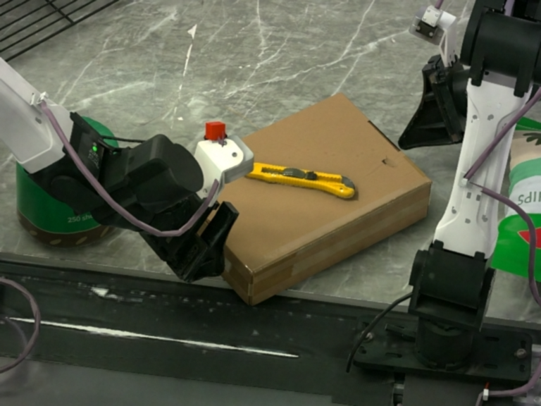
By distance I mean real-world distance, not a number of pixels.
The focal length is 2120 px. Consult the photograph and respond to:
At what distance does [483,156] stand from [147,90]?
60.0 cm

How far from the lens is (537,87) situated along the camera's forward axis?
247.0 cm

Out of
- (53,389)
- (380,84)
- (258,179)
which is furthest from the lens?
(380,84)

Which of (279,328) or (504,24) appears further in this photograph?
(279,328)

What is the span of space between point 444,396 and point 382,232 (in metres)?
0.250

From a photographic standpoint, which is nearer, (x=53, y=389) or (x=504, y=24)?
(x=504, y=24)

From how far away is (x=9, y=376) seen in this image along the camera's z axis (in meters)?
2.360

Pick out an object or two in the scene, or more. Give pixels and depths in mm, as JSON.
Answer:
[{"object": "black wire rack", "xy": [94, 11], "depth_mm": 2758}, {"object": "yellow box cutter", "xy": [346, 189], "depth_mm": 2478}]

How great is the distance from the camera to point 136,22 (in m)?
2.771

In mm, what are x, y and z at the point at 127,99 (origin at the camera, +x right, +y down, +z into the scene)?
(-180, -131, 2673)

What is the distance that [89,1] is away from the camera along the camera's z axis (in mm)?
2795

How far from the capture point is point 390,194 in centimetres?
249.4

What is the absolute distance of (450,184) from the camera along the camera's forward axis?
2.596 metres

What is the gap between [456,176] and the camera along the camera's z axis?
225.8 centimetres

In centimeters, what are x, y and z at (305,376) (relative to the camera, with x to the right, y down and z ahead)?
(3.9, 19.5, 237.6)

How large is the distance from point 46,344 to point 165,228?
0.206 m

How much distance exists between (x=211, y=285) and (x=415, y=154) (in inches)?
12.89

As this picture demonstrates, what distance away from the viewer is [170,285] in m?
2.482
